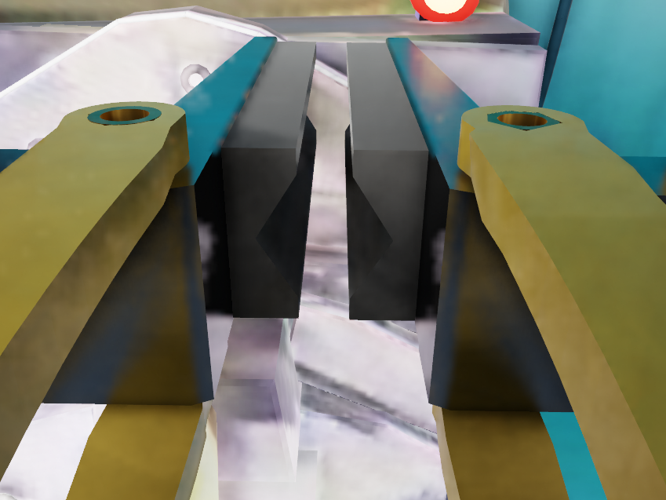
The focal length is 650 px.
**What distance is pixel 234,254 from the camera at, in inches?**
2.8 in.

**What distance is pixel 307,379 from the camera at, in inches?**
6.3 in.

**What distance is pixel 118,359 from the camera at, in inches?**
2.4 in.

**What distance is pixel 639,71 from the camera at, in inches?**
8.9 in.

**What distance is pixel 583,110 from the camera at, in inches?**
9.1 in.

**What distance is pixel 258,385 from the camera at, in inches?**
5.0 in.

